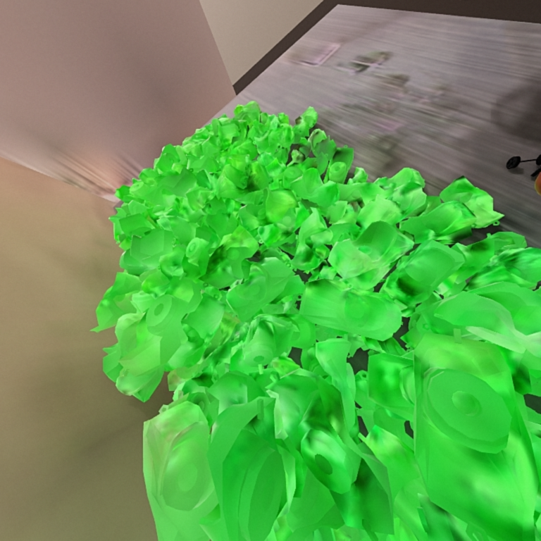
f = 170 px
**From the camera, how far is the point at (282, 468)?**
6.5 cm

**From the camera, how far is the point at (233, 368)?**
13.1 cm

**From the camera, how far is the point at (121, 335)?**
14.2 cm

**From the camera, how far is the point at (303, 344)?**
14.2 cm

**From the camera, how far is the point at (203, 515)?**
7.2 cm

